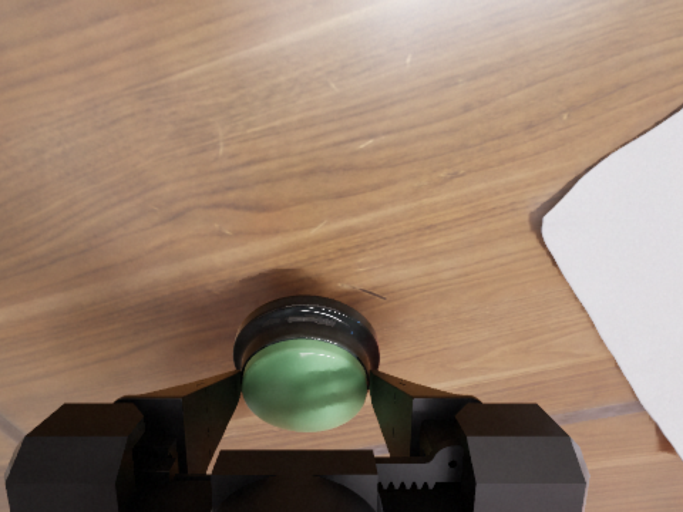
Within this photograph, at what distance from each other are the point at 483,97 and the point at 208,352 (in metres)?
0.264

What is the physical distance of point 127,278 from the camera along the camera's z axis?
24.9cm

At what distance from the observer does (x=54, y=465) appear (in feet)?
0.348

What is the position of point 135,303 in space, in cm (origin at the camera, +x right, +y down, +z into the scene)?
(-15.5, 3.6, 26.1)

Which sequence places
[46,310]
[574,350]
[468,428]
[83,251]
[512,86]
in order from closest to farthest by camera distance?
[468,428], [512,86], [83,251], [46,310], [574,350]

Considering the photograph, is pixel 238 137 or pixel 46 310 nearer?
pixel 238 137

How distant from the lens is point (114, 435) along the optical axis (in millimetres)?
112

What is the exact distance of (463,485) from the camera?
0.121 metres

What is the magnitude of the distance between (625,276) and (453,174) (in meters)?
0.150

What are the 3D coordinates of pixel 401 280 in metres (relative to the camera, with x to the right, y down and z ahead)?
(0.042, 0.017, 0.259)

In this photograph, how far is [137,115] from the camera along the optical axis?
0.635ft

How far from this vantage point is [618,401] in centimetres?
33.7

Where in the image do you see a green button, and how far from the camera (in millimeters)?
[296,337], 183 millimeters

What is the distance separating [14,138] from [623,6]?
12.89 inches

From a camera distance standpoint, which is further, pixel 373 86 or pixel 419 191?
pixel 419 191

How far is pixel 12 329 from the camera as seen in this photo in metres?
0.270

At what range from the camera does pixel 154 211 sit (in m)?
0.223

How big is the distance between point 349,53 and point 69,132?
0.164 metres
